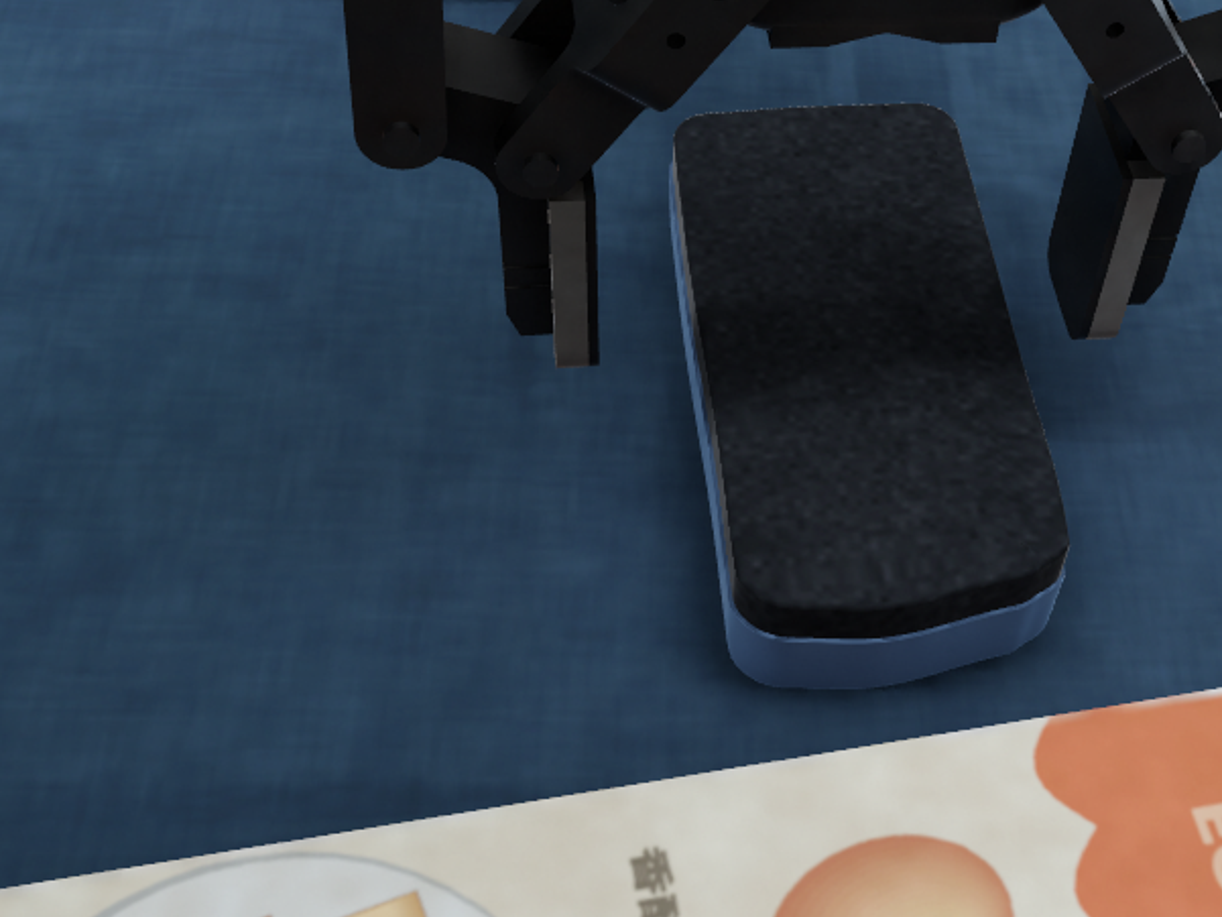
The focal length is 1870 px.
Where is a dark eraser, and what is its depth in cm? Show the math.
Location: (857, 350)
Edge pixels: (695, 414), (1024, 366)
Apparent span = √((1024 - 695)² + (414 - 366)²) = 332 px
Actual span ≈ 5.6 cm
Distance from the camera = focal length · actual span / apparent span = 1870 · 5.6 / 332 = 31.5 cm
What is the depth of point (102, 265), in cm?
34.1
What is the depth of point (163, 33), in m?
0.38
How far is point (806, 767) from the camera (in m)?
0.23
